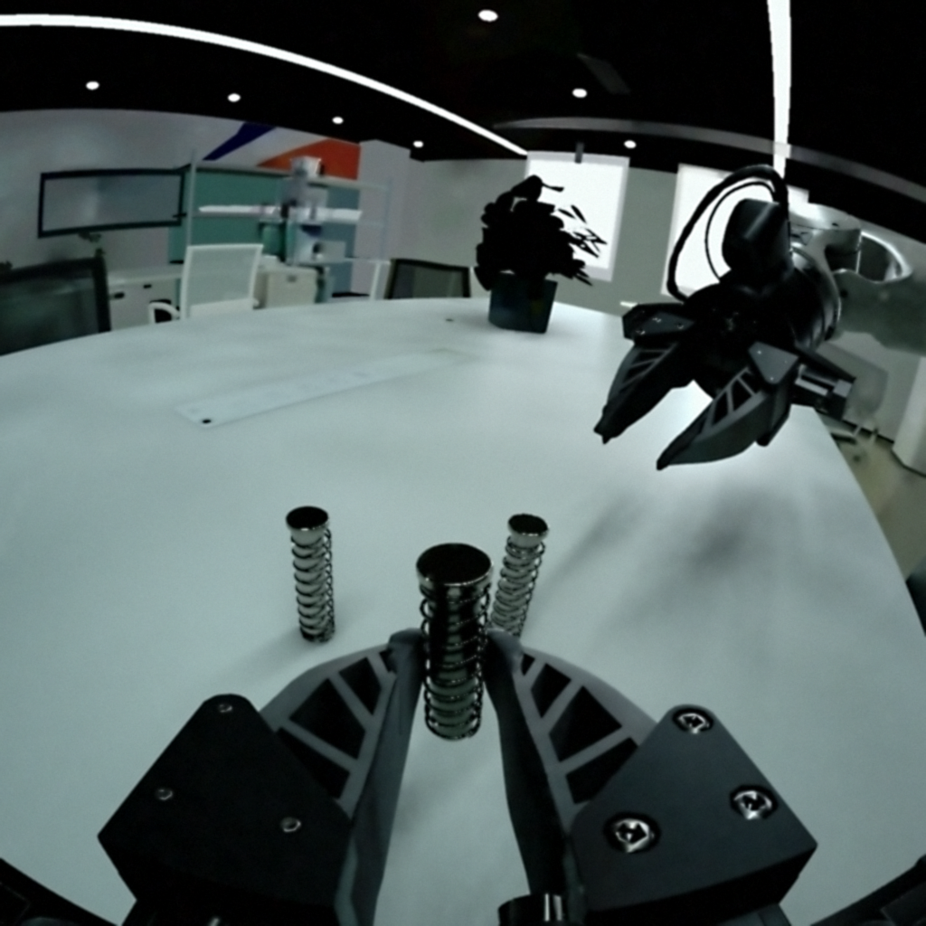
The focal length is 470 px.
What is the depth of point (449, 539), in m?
0.268
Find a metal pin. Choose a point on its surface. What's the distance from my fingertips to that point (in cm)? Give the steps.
Where the fingertips would meet: pixel (454, 656), depth: about 11.5 cm
Metal pin: pixel (474, 574), depth: about 9.4 cm
Ahead = object depth - fingertip depth = 9.4 - 11.5 = -2.1 cm
Right of the fingertips: about 0.4 cm
Down from the fingertips: about -2.7 cm
Total distance = sqrt(ahead^2 + right^2 + down^2) = sqrt((-2.1)^2 + 0.4^2 + (-2.7)^2) = 3.4 cm
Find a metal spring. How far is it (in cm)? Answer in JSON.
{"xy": [427, 710], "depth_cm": 11.4}
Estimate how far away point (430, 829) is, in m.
0.117
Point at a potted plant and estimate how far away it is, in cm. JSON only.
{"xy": [530, 231], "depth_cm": 84.5}
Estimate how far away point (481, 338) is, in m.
0.877
